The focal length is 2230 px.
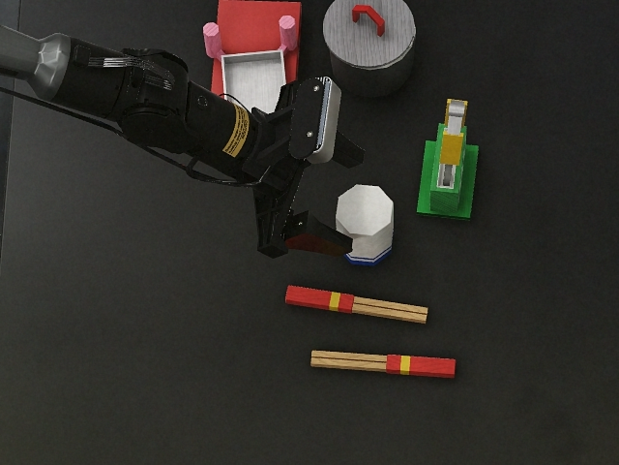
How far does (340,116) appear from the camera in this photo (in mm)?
2132

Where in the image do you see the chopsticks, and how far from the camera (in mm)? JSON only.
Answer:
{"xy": [425, 367], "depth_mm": 2007}

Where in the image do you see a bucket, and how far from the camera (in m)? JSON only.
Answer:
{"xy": [369, 83], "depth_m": 2.113}

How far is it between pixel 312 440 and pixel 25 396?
264 mm

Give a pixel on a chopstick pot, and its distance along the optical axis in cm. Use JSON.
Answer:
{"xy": [371, 227], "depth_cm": 200.7}

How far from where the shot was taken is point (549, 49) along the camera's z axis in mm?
2155

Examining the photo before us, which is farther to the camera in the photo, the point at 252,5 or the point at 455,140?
the point at 252,5

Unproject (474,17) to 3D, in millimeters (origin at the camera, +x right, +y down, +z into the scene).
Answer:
(161, -209, 2174)

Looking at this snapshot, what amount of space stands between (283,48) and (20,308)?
1.152ft

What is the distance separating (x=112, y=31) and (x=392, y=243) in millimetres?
358

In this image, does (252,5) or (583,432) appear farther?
(252,5)

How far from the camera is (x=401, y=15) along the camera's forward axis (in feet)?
6.892

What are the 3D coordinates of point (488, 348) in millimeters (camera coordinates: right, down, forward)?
(163, 105, 2024)

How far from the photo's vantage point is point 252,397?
6.601 ft

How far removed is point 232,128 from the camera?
6.205 feet

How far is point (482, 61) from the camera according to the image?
2153 millimetres

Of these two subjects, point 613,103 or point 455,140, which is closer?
point 455,140

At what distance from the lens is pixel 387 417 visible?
1.999m

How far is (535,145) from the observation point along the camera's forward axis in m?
2.111

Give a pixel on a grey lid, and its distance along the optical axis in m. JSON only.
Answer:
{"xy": [379, 32], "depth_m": 2.085}

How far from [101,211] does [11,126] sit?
0.425 feet
